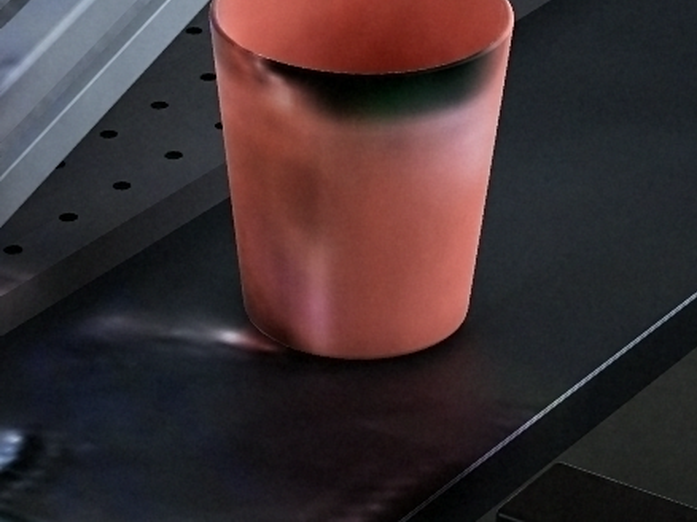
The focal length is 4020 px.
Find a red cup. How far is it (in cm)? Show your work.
Pixel: (333, 37)
Endpoints: (225, 155), (491, 155)
Span in pixels = 491 − 225 = 266 px
Actual span ≈ 7.5 cm
Distance = focal length × actual span ÷ span in pixels = 4020 × 7.5 ÷ 266 = 113.3 cm
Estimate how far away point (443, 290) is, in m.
1.141
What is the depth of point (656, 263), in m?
1.202
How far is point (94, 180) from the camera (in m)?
1.217
